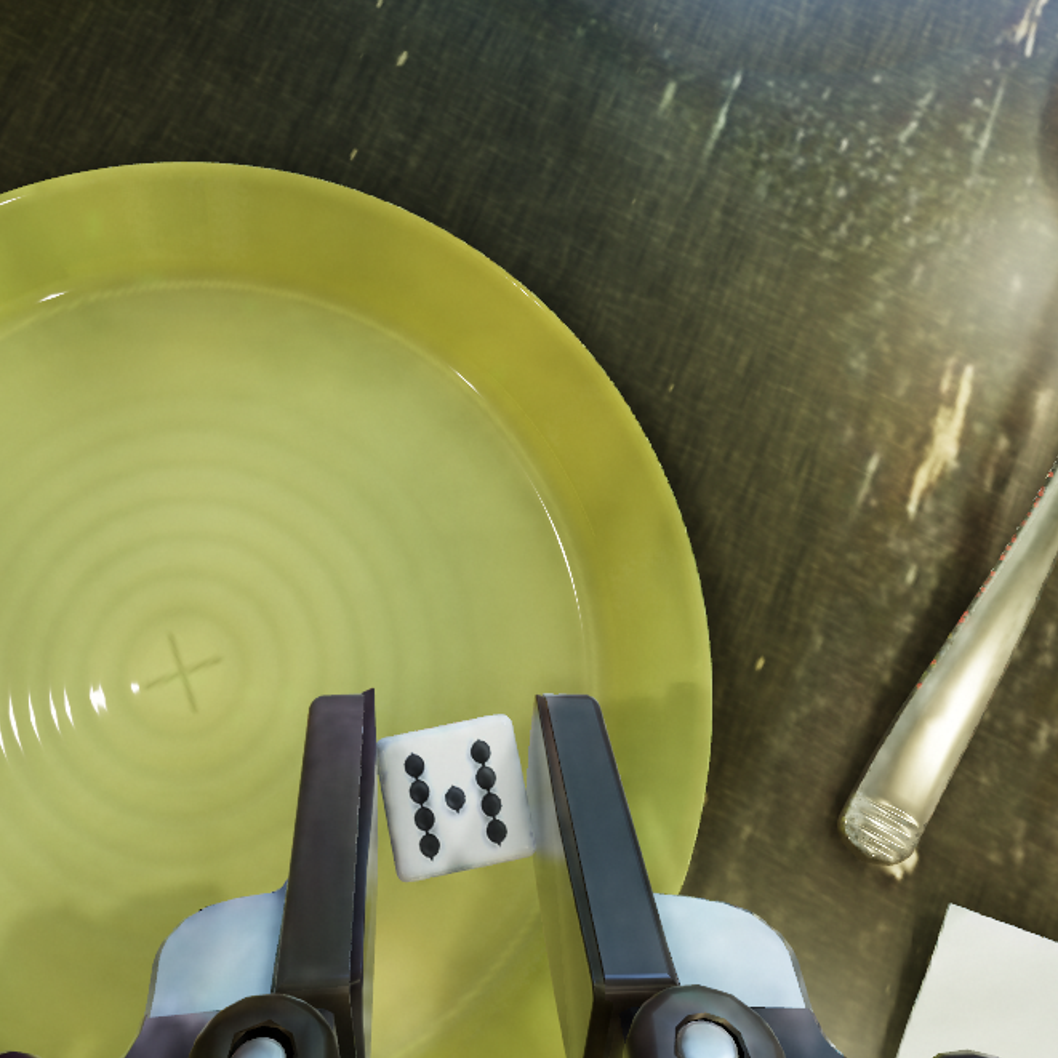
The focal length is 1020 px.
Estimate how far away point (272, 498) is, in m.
0.19
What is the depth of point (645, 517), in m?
0.18
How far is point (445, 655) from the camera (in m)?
0.19
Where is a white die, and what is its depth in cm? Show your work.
Pixel: (466, 796)
Endpoints: (439, 727), (468, 868)
Span in pixels = sqrt((468 - 439)^2 + (868 - 727)^2) = 144 px
True span ≈ 1.6 cm
Depth = focal length * true span / span in pixels = 1020 * 1.6 / 144 = 11.3 cm
